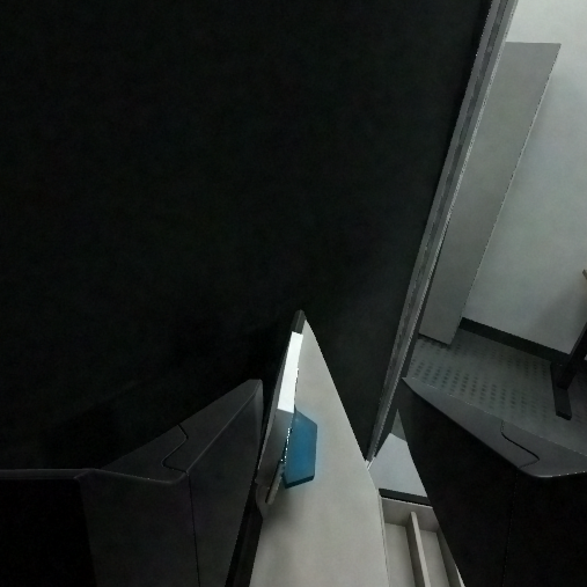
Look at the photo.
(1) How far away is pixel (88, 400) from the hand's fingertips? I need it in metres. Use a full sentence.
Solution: Measured from the fingertips, pixel (88, 400) is 0.122 metres away.
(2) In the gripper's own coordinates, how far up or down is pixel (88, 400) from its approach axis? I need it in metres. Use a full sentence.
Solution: In the end effector's frame, the vertical correction needed to align with pixel (88, 400) is 0.030 metres down.
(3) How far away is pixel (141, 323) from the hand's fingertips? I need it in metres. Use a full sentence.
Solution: Measured from the fingertips, pixel (141, 323) is 0.111 metres away.
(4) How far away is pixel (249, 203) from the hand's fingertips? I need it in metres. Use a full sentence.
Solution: Measured from the fingertips, pixel (249, 203) is 0.136 metres away.
